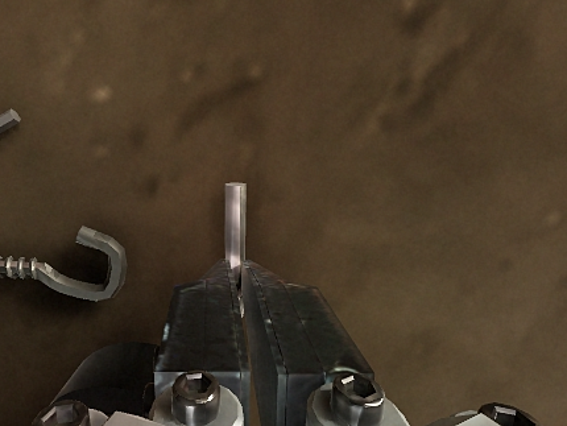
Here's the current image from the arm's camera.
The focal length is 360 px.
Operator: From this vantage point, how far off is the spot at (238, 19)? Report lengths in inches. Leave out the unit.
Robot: 3.8
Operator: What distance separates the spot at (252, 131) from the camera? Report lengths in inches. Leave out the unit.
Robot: 4.2
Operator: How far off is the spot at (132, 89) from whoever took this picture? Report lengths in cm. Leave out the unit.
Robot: 9.5
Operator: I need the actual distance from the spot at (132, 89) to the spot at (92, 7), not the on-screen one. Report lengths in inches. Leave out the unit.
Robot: 0.9
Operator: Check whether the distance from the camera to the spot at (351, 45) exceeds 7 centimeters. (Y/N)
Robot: Y.
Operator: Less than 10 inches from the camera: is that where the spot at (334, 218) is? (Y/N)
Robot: Y.
